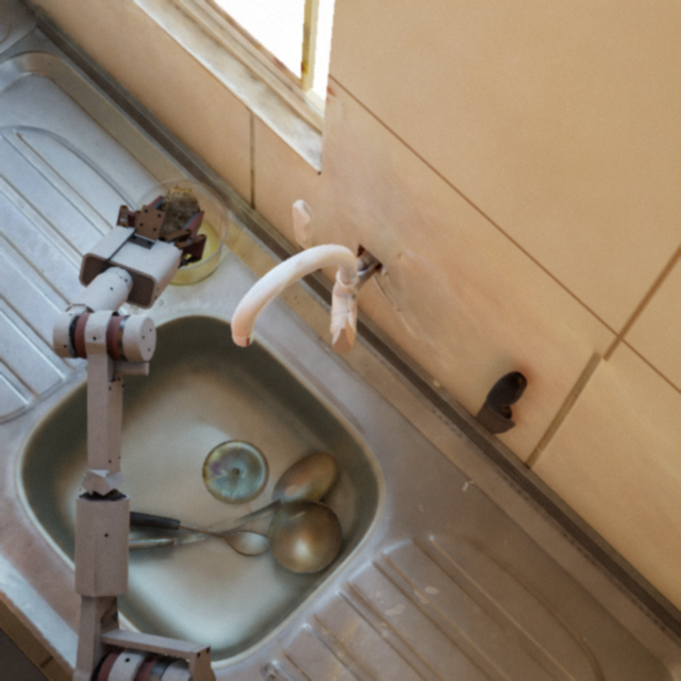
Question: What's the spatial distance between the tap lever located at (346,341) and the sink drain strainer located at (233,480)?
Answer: about 1.2ft

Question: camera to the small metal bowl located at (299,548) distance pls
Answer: about 5.6ft

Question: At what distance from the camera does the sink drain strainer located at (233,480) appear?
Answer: about 5.7ft

